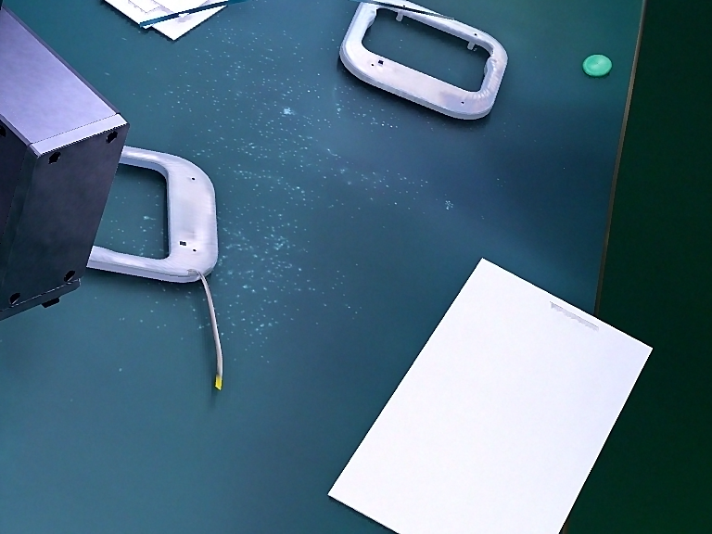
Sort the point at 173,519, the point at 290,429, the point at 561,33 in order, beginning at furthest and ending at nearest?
the point at 561,33 > the point at 290,429 > the point at 173,519

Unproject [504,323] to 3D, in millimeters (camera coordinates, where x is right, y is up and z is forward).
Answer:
(76, -29, 1160)

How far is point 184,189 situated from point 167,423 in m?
0.157

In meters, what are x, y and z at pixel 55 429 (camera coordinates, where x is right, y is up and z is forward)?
(-0.134, -0.073, 1.012)

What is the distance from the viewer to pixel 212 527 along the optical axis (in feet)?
3.273

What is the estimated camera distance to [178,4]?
1273mm

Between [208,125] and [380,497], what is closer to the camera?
[380,497]

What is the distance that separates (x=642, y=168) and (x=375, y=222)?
1.564 m

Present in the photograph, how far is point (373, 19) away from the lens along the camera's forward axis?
1.316m

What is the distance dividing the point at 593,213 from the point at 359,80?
15.3cm

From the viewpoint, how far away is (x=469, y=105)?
4.203ft

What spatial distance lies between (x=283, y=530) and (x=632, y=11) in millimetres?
548

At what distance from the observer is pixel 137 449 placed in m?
1.018

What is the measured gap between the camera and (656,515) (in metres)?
2.271

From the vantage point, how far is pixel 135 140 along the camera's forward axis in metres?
1.182

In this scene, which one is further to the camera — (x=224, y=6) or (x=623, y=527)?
(x=623, y=527)

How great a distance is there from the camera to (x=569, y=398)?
1.133 meters
